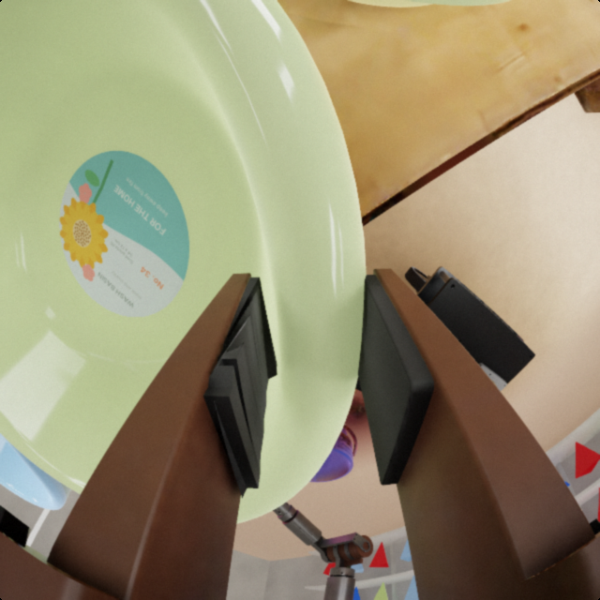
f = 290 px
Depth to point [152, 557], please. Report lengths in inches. 0.6 in, roughly.
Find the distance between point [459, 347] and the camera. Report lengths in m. The camera is 0.035 m from point [459, 347].
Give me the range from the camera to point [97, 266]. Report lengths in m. Point [97, 266] sits about 0.206 m away.
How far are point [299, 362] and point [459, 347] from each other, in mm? 37 mm
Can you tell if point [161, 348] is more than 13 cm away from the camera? Yep.
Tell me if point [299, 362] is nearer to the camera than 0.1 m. Yep.
